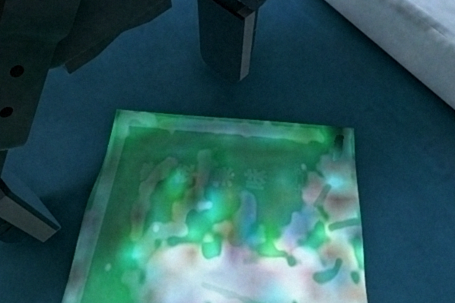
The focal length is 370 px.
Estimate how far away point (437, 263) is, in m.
0.126
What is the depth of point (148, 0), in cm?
8.6
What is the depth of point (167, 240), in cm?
12.4
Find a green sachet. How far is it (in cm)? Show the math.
Location: (238, 200)
Edge pixels: (79, 233), (363, 256)
Size in the image = sqrt((363 - 79)^2 + (256 - 233)^2) = 285 px
True size ≈ 9.8 cm
Depth = focal length * true size / size in the image = 370 * 9.8 / 285 = 12.7 cm
